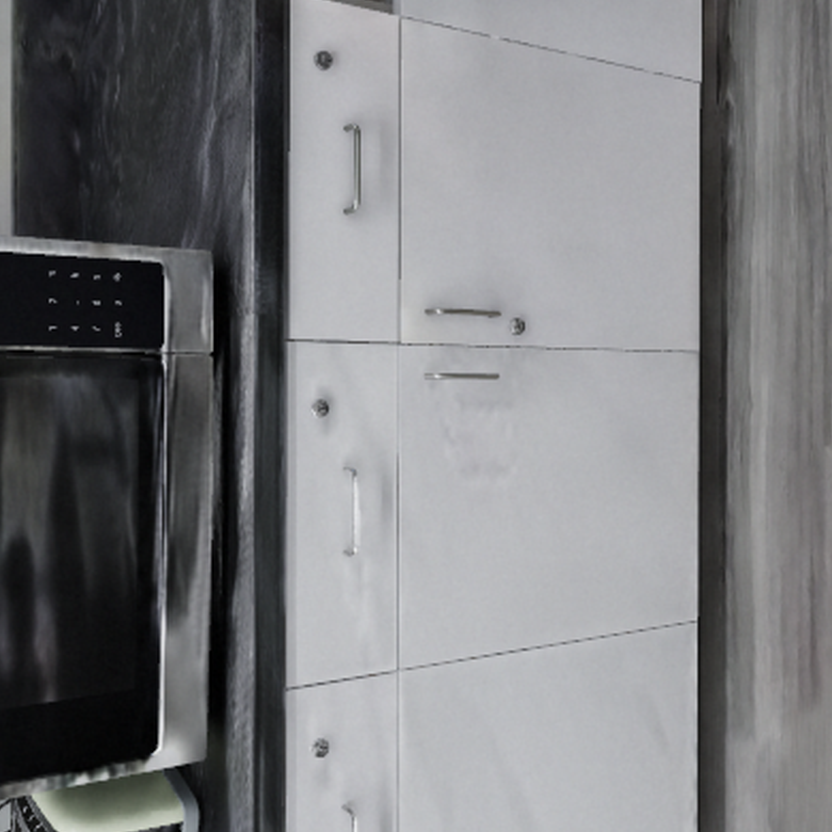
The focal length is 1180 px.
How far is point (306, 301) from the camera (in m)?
1.403
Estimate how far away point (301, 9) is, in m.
1.398
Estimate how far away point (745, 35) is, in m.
1.856
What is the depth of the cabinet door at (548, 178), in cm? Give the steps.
Actual size ≈ 40.9 cm
Opposite edges: (546, 347), (551, 51)
Size in pixels = sqrt((551 - 546)^2 + (347 - 51)^2) = 296 px
Depth = focal length * actual size / size in pixels = 1180 * 40.9 / 296 = 163.0 cm
